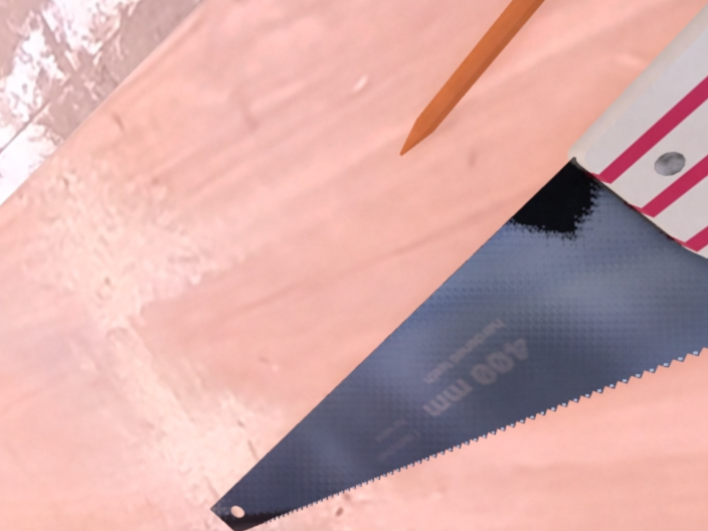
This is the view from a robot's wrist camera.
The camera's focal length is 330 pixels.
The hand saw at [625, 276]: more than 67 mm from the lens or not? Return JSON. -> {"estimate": true}
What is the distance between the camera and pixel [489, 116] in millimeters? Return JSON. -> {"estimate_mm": 156}
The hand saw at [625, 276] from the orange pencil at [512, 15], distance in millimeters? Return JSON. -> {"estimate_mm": 125}
